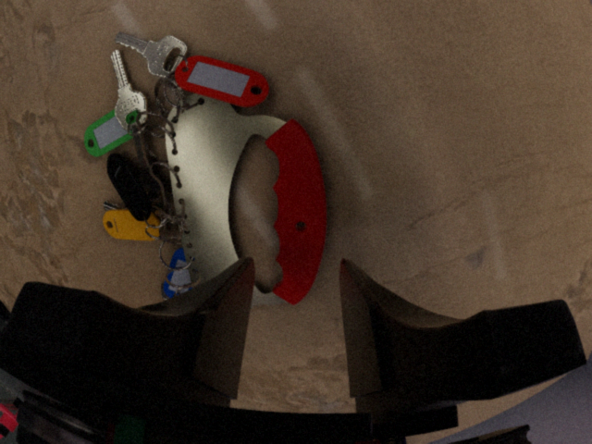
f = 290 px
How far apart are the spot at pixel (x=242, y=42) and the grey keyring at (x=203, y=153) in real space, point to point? 2.5in
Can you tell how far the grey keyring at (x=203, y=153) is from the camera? 5.9in
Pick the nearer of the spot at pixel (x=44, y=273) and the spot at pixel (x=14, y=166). The spot at pixel (x=14, y=166)
